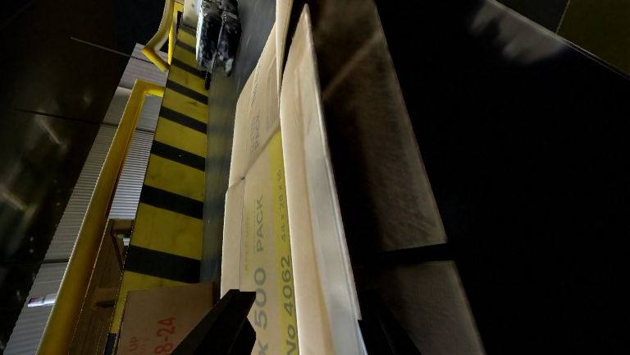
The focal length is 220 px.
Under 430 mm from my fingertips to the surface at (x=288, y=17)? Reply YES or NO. YES
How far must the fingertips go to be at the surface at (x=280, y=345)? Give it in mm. About 156 mm
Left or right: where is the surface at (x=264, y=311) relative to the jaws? Left
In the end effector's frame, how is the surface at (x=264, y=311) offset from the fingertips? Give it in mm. Left: 52 mm, down: 90 mm, forward: 151 mm
